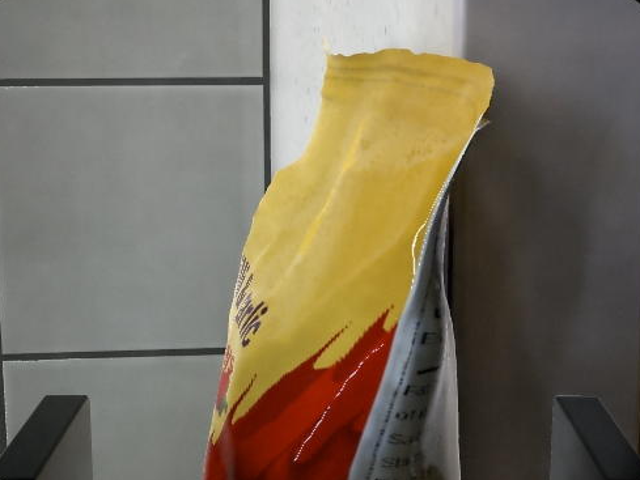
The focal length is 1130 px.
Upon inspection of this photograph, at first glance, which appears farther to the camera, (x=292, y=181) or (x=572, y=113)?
(x=292, y=181)

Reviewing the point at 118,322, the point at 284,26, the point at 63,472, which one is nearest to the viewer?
the point at 63,472

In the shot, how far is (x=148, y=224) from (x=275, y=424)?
0.66m

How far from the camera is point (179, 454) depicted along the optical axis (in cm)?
86.1

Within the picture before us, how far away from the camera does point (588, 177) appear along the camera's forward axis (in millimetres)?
205

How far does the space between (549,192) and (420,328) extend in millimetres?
54

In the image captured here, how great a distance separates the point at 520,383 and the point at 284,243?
52 millimetres

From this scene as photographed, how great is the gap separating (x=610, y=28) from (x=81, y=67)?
646 millimetres

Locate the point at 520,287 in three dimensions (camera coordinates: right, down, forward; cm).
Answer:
(3.7, 0.9, 20.8)

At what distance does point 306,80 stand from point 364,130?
0.31 m

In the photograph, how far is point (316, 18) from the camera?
0.46 m

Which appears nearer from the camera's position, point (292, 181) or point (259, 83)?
point (292, 181)

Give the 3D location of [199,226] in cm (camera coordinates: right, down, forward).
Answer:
(-8.9, -1.0, 83.1)

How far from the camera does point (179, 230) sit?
0.83 m

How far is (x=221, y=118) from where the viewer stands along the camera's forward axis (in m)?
0.82

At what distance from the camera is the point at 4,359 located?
835 millimetres

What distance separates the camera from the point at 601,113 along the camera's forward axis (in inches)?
8.00

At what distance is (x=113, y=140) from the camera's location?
81.4 centimetres

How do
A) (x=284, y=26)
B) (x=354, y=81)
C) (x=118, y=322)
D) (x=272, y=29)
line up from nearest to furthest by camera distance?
(x=354, y=81), (x=284, y=26), (x=272, y=29), (x=118, y=322)

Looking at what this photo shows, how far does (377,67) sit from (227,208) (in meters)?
0.62

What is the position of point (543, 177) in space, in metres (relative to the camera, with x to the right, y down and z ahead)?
(0.041, -0.011, 0.204)

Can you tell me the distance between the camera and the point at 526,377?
211 mm

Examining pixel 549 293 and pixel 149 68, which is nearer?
pixel 549 293
